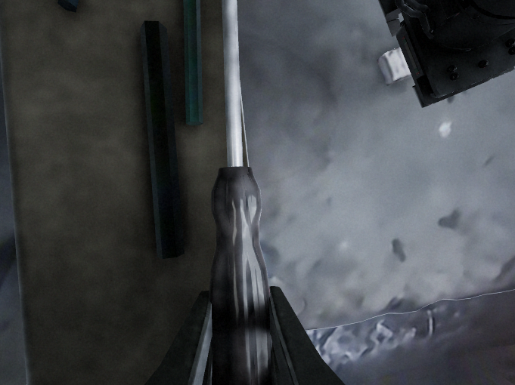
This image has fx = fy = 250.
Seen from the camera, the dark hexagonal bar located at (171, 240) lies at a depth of 0.109 meters.
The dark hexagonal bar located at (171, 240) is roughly 0.012 meters across.
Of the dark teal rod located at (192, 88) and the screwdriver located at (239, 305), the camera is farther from the dark teal rod.
